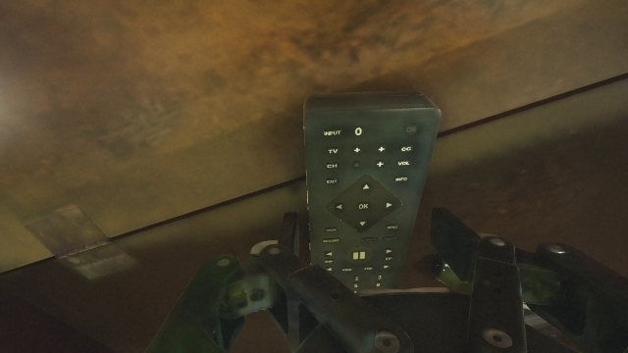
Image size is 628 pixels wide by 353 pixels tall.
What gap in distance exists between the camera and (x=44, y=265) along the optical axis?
0.651 feet

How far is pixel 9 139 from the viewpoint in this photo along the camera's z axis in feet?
0.504

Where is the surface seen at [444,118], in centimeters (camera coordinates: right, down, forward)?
(6.5, -2.9, 14.6)

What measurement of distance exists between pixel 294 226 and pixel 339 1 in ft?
0.330

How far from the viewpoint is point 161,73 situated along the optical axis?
0.137 metres

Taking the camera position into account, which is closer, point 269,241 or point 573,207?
point 269,241

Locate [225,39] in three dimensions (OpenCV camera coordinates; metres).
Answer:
(-0.040, -0.061, 0.129)

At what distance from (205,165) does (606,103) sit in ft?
0.680

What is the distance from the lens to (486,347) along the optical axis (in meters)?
0.064

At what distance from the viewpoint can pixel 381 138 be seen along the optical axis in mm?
119

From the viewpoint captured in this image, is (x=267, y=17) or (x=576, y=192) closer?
(x=267, y=17)

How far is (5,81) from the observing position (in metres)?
0.139

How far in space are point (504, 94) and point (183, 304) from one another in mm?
161

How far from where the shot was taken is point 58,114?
147 mm

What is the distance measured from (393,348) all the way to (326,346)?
0.056 feet

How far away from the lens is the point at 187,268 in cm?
20.6

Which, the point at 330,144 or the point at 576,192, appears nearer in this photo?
the point at 330,144

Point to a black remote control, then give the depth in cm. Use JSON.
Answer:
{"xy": [378, 168], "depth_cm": 12.8}
